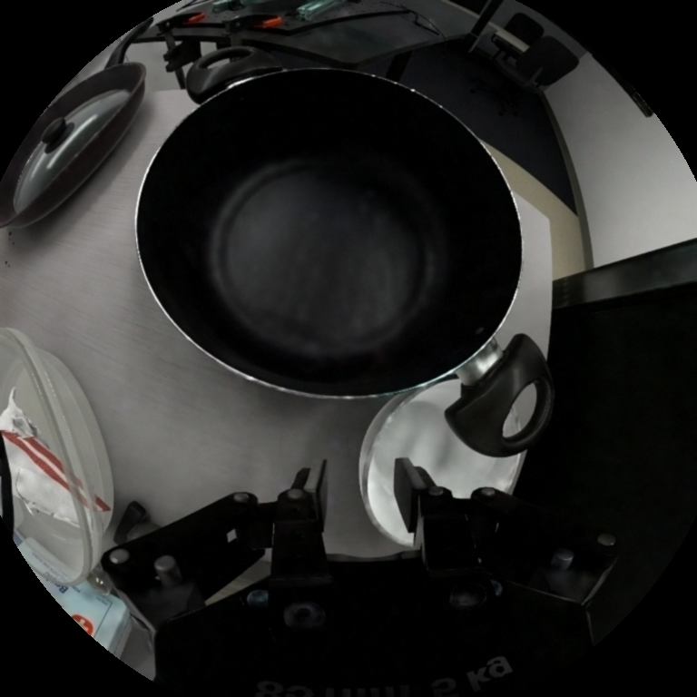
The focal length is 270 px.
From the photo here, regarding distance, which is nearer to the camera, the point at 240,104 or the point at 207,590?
the point at 207,590

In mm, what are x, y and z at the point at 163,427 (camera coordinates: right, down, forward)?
(-161, 69, 187)

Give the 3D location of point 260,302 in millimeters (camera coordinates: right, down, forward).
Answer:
(-72, -38, 208)

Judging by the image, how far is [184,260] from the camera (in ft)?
0.556

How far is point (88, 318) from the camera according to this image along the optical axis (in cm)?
17.3

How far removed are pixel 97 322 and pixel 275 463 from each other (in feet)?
0.723

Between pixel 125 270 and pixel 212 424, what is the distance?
0.559 feet

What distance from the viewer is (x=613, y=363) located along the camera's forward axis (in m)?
0.221

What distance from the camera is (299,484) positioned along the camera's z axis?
10.1cm

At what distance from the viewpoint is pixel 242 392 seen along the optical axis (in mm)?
204

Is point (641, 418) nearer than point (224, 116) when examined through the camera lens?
No

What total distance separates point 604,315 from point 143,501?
0.592 m

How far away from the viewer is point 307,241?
8.61 inches

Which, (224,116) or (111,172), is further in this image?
(111,172)

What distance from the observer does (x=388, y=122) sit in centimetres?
18.1

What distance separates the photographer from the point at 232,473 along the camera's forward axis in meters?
0.197

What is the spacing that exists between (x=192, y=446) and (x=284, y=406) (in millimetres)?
92
